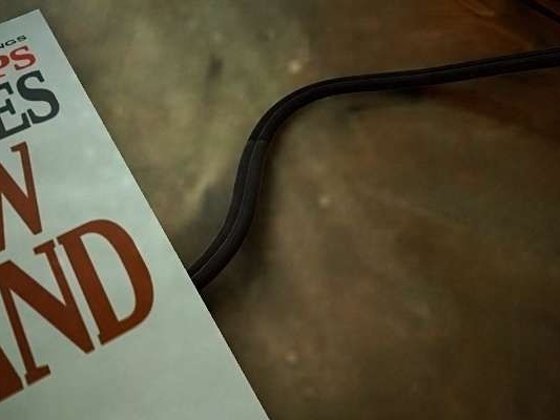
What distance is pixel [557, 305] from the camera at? around 4.4 in
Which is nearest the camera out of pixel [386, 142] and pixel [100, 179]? pixel [100, 179]
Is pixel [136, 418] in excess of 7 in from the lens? no
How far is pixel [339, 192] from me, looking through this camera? around 4.8 in
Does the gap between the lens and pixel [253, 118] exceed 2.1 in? yes
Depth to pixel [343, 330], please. around 4.1 in
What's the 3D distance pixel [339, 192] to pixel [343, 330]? around 1.3 in
